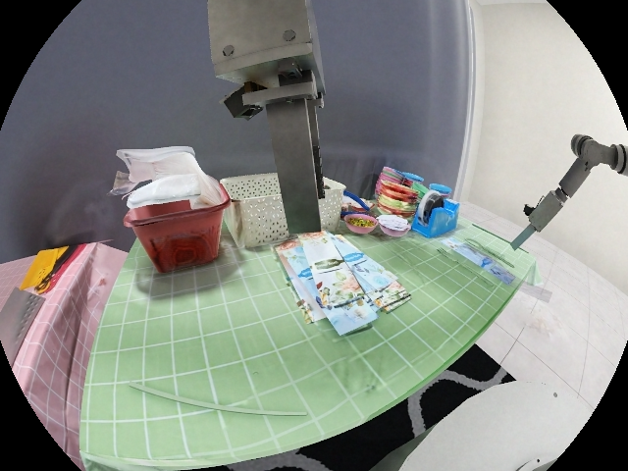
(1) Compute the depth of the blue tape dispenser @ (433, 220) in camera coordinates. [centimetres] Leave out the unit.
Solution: 49.9
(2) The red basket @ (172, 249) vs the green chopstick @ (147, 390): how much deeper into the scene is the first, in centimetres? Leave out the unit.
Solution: 16.9
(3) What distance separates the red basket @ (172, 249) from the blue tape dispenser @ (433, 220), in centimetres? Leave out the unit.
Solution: 55.1
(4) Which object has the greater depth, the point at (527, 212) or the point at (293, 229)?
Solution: point at (527, 212)
